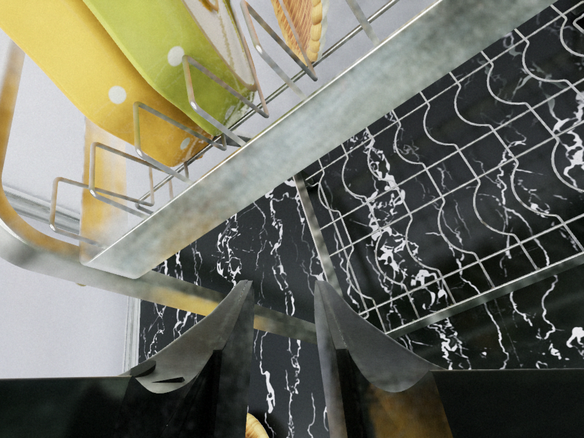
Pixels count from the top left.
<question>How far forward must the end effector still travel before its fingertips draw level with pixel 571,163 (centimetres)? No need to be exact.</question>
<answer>Pixel 571,163 is 25 cm ahead.</answer>
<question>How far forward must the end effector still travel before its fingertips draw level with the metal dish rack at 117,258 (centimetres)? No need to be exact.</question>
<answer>The metal dish rack at 117,258 is 4 cm ahead.</answer>
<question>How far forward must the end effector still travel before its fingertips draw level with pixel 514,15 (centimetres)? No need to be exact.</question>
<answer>Pixel 514,15 is 6 cm ahead.</answer>
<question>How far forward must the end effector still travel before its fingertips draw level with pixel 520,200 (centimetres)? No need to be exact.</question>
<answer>Pixel 520,200 is 19 cm ahead.</answer>
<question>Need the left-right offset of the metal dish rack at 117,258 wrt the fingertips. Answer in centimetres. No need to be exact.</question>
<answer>Around 8 cm left.</answer>
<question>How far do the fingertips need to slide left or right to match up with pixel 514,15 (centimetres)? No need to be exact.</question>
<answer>7 cm right to line up with pixel 514,15.</answer>
